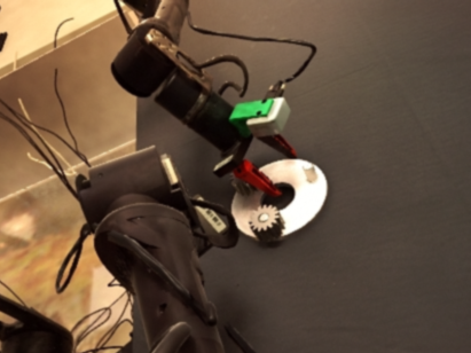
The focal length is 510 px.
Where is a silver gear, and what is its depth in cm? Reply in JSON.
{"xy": [259, 227], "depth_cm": 64.1}
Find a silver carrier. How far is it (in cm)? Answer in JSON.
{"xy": [315, 201], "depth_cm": 66.3}
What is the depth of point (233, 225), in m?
0.46
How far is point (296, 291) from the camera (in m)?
0.60
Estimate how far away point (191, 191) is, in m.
0.79
